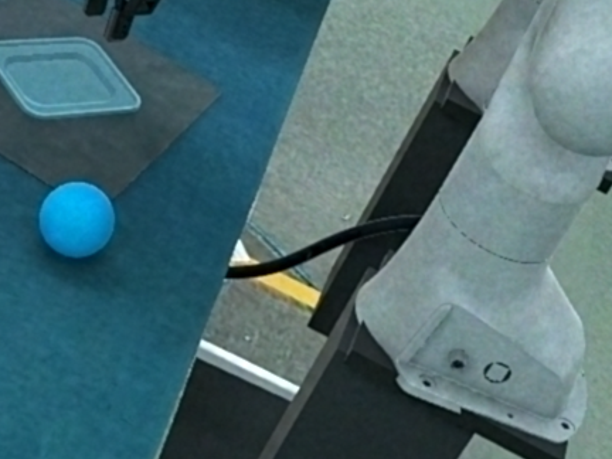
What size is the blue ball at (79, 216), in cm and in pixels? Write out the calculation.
Real span ≈ 6.4 cm
Opposite edges: (50, 246), (103, 193)
Apparent span = sqrt((103 - 50)^2 + (246 - 193)^2) = 75 px
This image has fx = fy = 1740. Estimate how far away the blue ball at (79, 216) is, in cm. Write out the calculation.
Distance = focal length * real span / apparent span = 1740 * 6.4 / 75 = 148.5 cm
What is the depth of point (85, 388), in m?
1.385
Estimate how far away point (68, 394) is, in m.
1.373
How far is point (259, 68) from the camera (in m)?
1.879
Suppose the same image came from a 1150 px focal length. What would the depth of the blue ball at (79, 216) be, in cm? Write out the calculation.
Distance = focal length * real span / apparent span = 1150 * 6.4 / 75 = 98.1 cm
